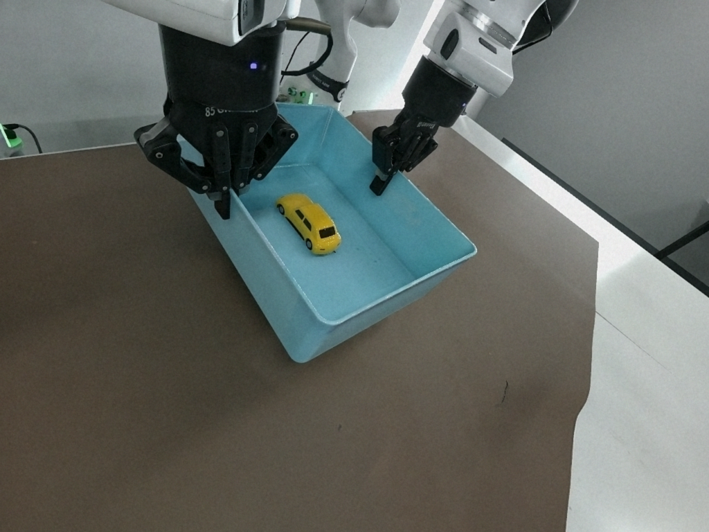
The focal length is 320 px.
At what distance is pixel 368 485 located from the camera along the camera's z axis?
0.324 meters

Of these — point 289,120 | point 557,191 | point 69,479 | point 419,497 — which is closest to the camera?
point 69,479

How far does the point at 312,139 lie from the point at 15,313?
41.6 centimetres

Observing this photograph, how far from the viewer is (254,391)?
33.8 centimetres

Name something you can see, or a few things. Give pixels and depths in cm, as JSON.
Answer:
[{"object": "yellow toy car", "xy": [313, 232], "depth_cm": 40.5}]

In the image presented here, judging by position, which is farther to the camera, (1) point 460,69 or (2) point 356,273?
(2) point 356,273

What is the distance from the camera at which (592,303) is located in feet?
2.497

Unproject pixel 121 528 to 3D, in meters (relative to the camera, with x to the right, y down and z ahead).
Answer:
(-0.176, 0.198, 0.239)

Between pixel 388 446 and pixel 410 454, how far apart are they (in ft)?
0.093

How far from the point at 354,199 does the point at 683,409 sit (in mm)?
782

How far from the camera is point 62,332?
304 mm

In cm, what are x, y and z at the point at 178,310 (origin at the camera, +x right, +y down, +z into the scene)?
(-20.1, 5.1, 36.1)

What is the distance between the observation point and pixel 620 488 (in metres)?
0.451

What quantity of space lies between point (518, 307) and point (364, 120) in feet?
2.088

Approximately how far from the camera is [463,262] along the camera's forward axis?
1.241ft

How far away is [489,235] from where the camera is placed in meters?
0.772

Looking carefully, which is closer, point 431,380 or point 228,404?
point 228,404

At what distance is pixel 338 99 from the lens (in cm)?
95.6
